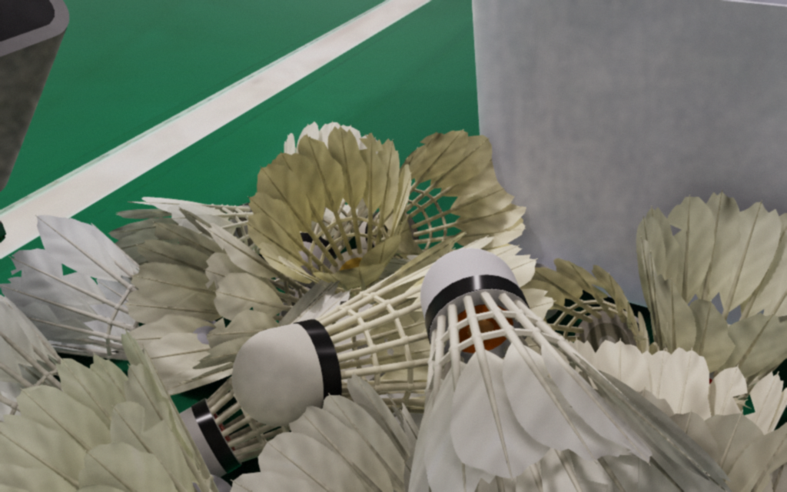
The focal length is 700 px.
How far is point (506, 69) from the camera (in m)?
0.26
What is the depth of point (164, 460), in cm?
16.8
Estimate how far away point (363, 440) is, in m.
0.18
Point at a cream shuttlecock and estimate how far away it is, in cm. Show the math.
Position in the image: (293, 176)
Endpoints: (257, 176), (401, 231)
Apparent size = √((401 − 257)² + (231 − 176)²) = 154 px
Actual size ≈ 5.8 cm
Distance from the camera = focal length × actual size / apparent size = 700 × 5.8 / 154 = 26.4 cm
